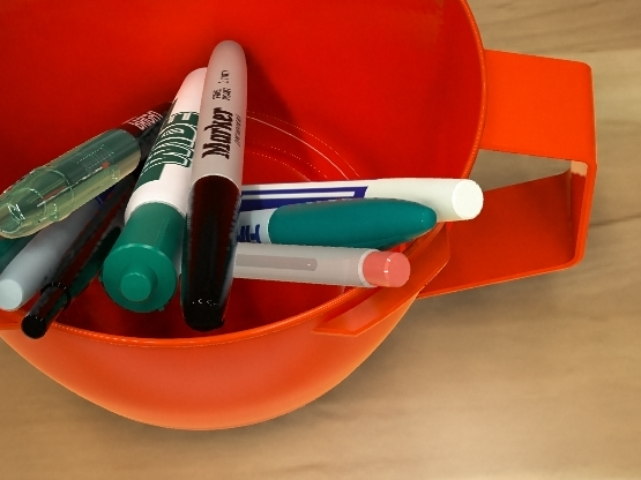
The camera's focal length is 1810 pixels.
Q: how far away is pixel x=344, y=120 from the marker @ x=230, y=112
Measure in centimeters. Just the number.
A: 5.2
Q: what is distance of the marker @ x=230, y=112 to the camera
Measure in centimeters. Just the number.
A: 44.2
Q: How far into the scene is pixel x=344, y=120, counting from the camera, in centimeters? Just the number.
A: 48.5
Q: Now determine: pixel x=599, y=325 or pixel x=69, y=354, which is farther from the camera?
A: pixel x=599, y=325
Q: Is the separation between pixel x=410, y=428 and the camera under 20 cm?
A: no
Q: Can you tell how far pixel x=237, y=192 is from the camera, in centimeters? Just the number.
A: 41.2
Q: What depth would a depth sensor at the camera report for pixel x=552, y=65, in centimeters? Just the number.
A: 41.7
Q: For this image, is pixel x=531, y=133 less than 70 cm away from the camera?
A: yes
